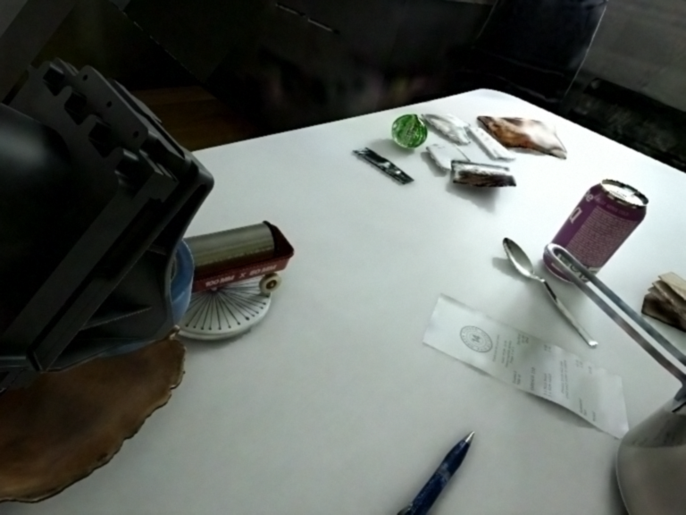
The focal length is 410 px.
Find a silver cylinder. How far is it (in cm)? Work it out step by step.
Pixel: (238, 253)
Endpoints: (227, 229), (236, 266)
Size in the image = sqrt((236 - 227)^2 + (266 - 229)^2) = 38 px
True size: about 3.1 cm
Distance from the camera = focal length * true size / size in the image = 410 * 3.1 / 38 = 33.4 cm
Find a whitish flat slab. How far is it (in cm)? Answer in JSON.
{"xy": [441, 151], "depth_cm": 72.2}
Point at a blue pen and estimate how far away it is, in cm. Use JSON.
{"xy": [442, 474], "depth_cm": 28.2}
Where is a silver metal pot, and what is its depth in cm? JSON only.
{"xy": [662, 477], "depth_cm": 27.6}
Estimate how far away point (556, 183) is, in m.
0.755
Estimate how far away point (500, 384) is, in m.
0.368
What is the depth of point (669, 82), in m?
1.483
